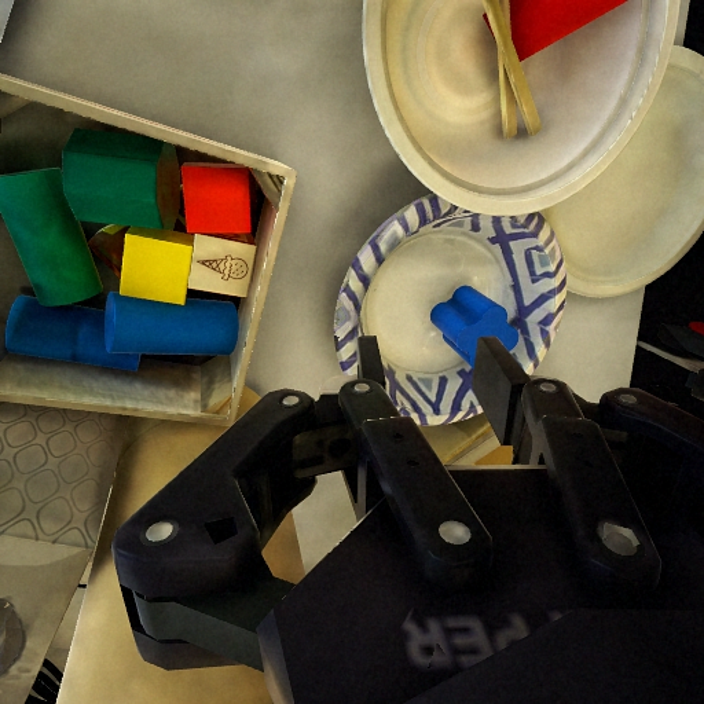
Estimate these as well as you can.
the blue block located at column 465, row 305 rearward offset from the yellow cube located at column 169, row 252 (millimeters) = 80
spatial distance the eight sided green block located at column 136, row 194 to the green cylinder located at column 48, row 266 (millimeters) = 58
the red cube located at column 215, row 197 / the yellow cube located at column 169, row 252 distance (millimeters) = 33
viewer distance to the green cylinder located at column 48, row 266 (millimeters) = 221
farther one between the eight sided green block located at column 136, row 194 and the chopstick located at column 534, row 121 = chopstick
